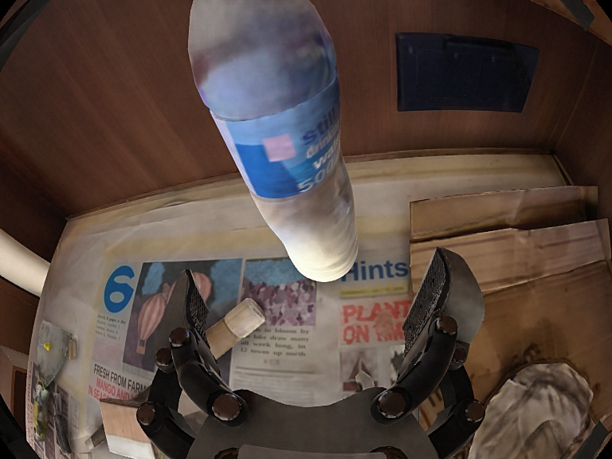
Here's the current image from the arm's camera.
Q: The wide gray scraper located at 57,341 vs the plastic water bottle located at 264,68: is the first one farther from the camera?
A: Yes
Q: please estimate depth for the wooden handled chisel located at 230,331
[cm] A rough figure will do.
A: 18 centimeters
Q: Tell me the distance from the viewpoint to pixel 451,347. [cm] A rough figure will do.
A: 6 centimeters
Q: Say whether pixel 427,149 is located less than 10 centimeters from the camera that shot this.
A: No
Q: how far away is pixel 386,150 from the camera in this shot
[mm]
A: 268 millimeters
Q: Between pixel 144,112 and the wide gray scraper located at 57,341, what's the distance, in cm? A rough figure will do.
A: 37 centimeters
